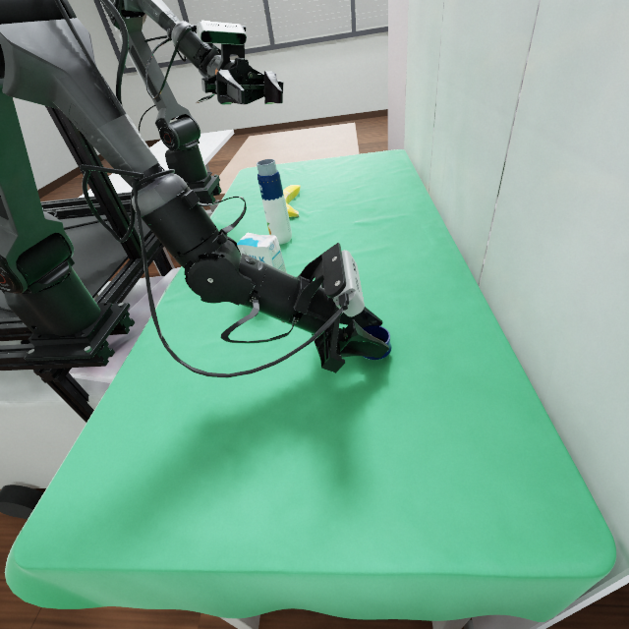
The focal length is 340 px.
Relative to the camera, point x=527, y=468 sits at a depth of 34.7 cm.
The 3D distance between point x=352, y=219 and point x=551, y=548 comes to 68.2 cm.
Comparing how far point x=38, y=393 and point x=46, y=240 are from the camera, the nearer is point x=46, y=240.
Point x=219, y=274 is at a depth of 36.3 cm.
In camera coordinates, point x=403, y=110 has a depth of 156.2 cm.
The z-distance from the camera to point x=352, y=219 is 81.6 cm.
